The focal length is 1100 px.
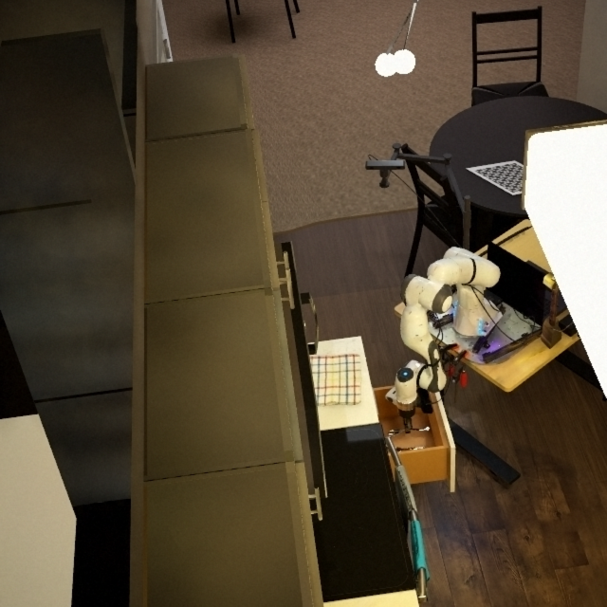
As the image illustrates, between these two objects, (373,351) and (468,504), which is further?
(373,351)

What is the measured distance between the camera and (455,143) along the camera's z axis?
587.2cm

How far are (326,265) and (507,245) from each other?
1.43 m

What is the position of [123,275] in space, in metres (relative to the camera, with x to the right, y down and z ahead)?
(-0.690, -0.107, 4.232)

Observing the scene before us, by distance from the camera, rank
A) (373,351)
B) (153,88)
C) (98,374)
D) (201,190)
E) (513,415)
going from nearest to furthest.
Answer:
(201,190)
(153,88)
(98,374)
(513,415)
(373,351)

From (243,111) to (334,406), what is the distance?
1.40 m

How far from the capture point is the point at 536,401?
5472 mm

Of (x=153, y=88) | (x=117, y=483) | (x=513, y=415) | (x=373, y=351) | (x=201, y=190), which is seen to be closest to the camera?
(x=201, y=190)

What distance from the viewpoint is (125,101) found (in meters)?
3.92

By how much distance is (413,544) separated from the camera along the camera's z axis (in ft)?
12.84

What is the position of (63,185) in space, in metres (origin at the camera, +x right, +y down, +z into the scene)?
(-0.857, -0.421, 3.929)

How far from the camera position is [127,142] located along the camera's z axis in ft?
12.79

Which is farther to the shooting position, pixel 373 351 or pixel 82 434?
pixel 373 351

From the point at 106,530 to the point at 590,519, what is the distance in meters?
2.20

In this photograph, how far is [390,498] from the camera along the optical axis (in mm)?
3977

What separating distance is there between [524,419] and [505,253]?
3.408 ft

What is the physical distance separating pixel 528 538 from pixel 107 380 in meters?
1.97

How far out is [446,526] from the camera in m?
4.96

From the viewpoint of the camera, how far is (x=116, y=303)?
432.3cm

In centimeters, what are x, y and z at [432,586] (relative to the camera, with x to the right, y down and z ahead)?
(55.2, 121.7, 474.1)

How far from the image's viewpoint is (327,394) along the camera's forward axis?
4.37 m

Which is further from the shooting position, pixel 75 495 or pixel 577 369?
pixel 577 369

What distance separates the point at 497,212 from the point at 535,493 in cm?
137.5
